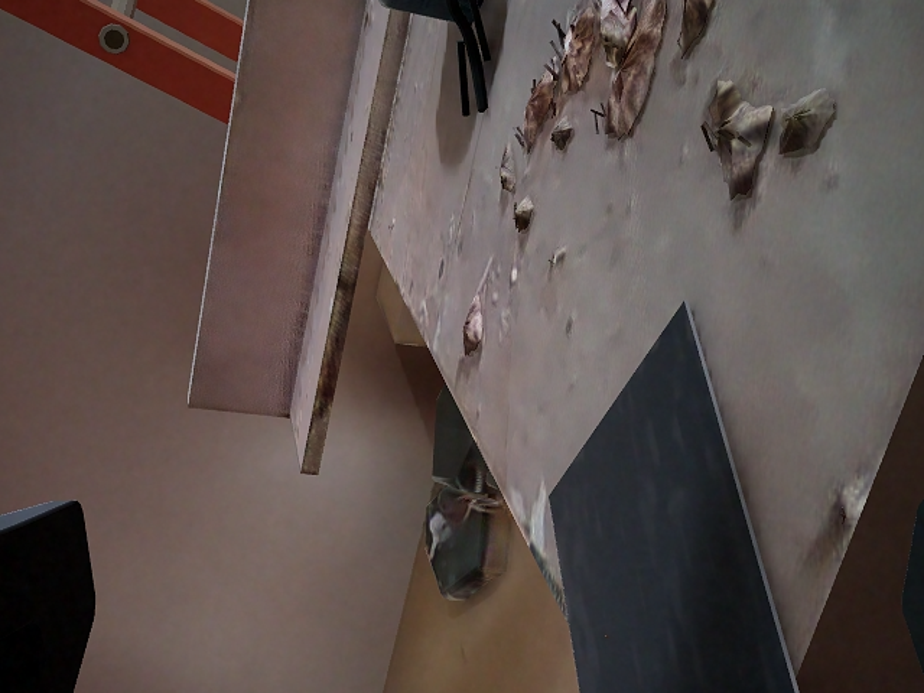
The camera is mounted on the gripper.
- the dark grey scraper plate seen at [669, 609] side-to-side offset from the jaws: Right by 0.04 meters.
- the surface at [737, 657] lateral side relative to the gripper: Right.
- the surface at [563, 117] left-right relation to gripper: Right.
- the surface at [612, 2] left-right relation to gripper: Right.
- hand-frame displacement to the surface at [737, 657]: Right by 0.05 meters / down by 0.08 meters / forward by 0.08 meters.
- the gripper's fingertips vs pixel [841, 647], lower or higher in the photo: Higher.
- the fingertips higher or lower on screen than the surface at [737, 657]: Higher.
